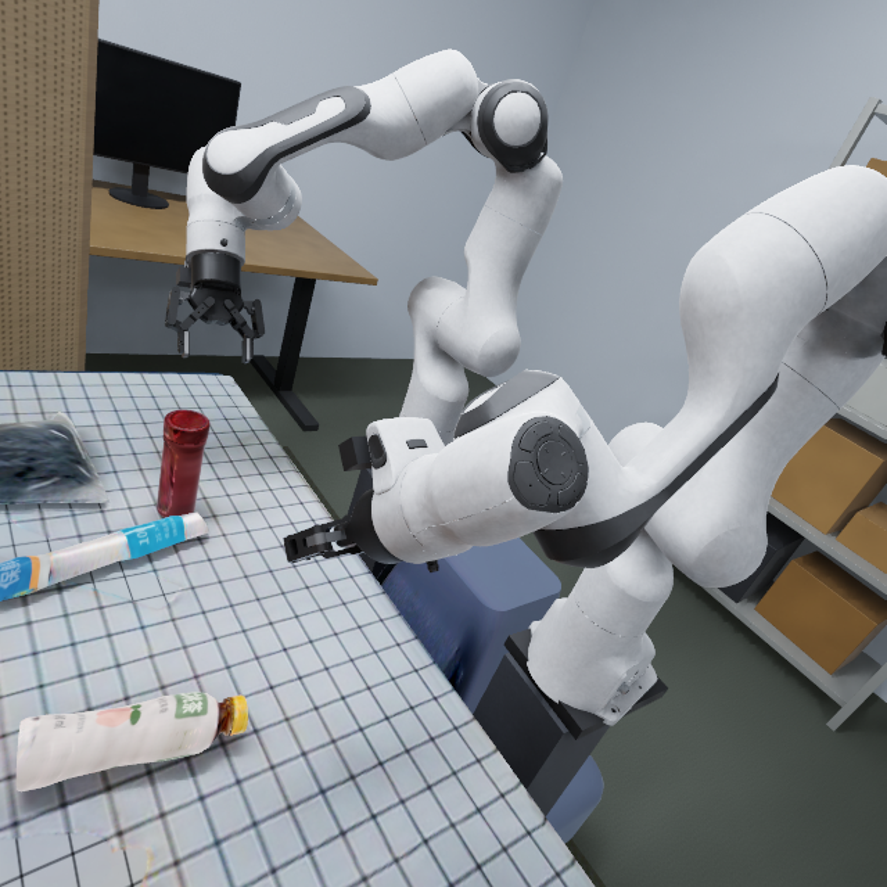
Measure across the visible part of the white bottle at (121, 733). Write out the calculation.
True span ≈ 5.6 cm
Endpoints: (116, 708), (127, 764)
Apparent span = √((127 − 116)² + (764 − 708)²) = 57 px
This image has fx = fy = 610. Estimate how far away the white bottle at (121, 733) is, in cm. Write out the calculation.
Depth = focal length × true span / apparent span = 610 × 5.6 / 57 = 59.9 cm
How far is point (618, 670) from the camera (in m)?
0.838
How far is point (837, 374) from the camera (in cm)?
65.2
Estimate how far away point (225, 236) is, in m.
0.954
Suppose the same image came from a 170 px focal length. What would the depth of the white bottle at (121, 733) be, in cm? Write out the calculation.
Depth = focal length × true span / apparent span = 170 × 5.6 / 57 = 16.7 cm
